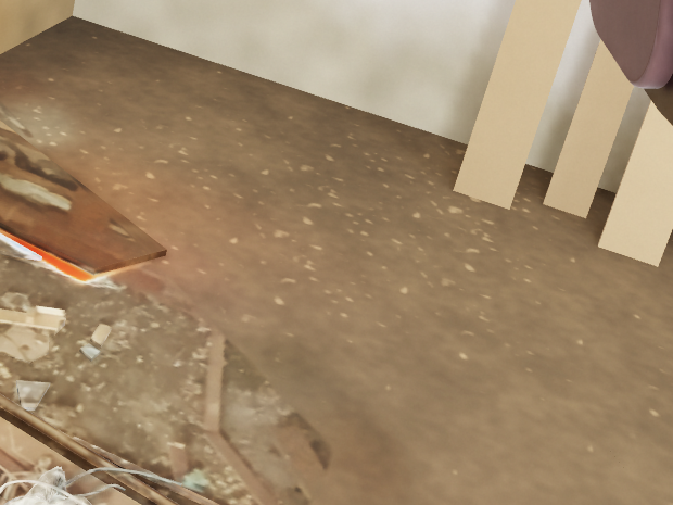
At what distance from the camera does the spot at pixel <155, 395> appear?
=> 1.93 metres
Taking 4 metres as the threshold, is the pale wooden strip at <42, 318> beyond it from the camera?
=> nope
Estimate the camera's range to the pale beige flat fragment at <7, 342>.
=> 1.94 metres
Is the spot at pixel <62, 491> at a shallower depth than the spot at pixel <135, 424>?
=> yep
